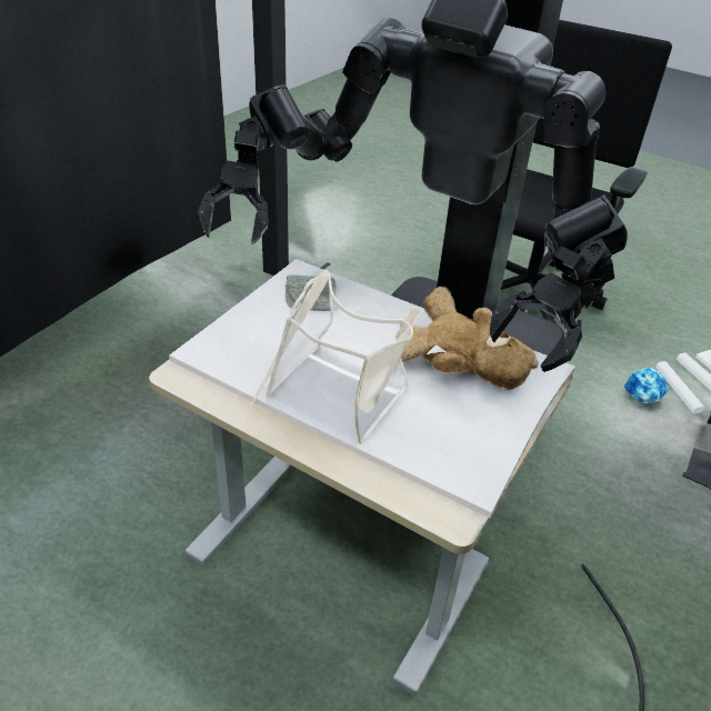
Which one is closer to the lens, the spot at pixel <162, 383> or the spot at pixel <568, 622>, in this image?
The spot at pixel <162, 383>
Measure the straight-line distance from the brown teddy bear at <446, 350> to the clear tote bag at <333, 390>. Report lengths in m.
Around 0.31 metres
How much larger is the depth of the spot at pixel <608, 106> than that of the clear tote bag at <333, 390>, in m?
Around 1.25 metres
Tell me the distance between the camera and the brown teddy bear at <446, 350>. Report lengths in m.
Around 1.59 metres
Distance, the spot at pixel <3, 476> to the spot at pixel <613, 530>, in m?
Around 1.82 metres
